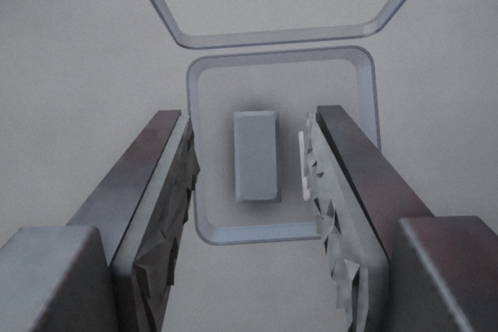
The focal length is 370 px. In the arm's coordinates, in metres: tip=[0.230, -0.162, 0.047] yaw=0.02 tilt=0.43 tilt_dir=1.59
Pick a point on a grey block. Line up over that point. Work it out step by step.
Grey block: pixel (250, 139)
Going straight down, the gripper lands at: (251, 140)
Gap right in the image ≈ 0.000 m
Gap up in the image ≈ 0.000 m
Image right, in the arm's axes = (cos(yaw), sin(yaw)) = (cos(0.02), sin(0.02)) = (1.000, 0.020)
Image up, in the arm's axes = (-sin(yaw), cos(yaw)) = (-0.020, 1.000)
Move = gap right * image right + gap up * image up = 0.000 * (1.000, 0.020) + 0.000 * (-0.020, 1.000) = (0.000, 0.000) m
Target = tip + move = (0.230, -0.162) + (0.000, 0.000) = (0.230, -0.162) m
Distance to move = sqrt(0.000^2 + 0.000^2) = 0.000 m
Lined up before moving (within 0.02 m)? 0.000 < 0.02, so yes
